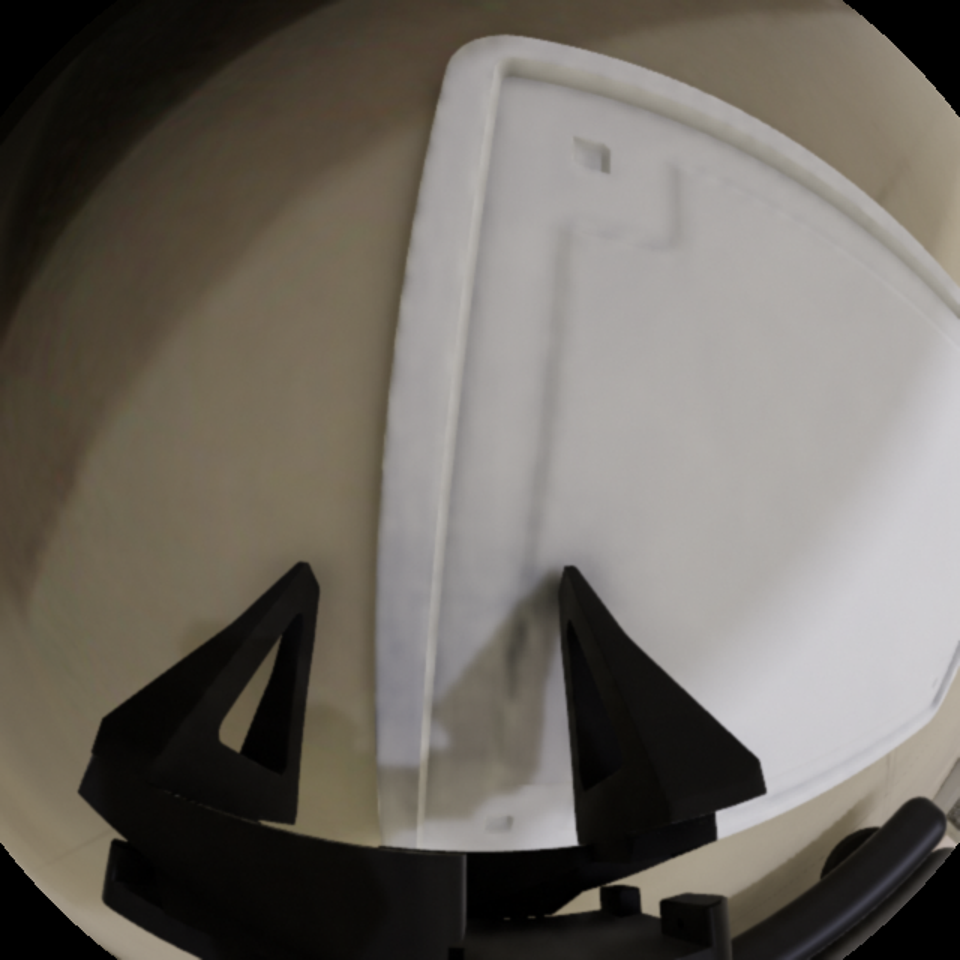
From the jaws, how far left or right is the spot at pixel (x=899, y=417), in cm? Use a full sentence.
Compared with the fingertips, the spot at pixel (x=899, y=417) sits off to the side by 22.0 cm to the right.

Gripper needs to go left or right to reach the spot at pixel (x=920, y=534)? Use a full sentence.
The side of the gripper that the spot at pixel (x=920, y=534) is on is the right.

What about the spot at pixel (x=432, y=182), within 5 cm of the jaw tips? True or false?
false

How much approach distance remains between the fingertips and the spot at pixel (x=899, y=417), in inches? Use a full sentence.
Depth-wise, along the approach, the spot at pixel (x=899, y=417) lies in front of the fingers by 1.8 in.

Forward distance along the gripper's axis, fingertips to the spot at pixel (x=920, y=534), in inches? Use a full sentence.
Only counting the approach direction, the spot at pixel (x=920, y=534) is forward of the fingertip plane by 0.6 in.

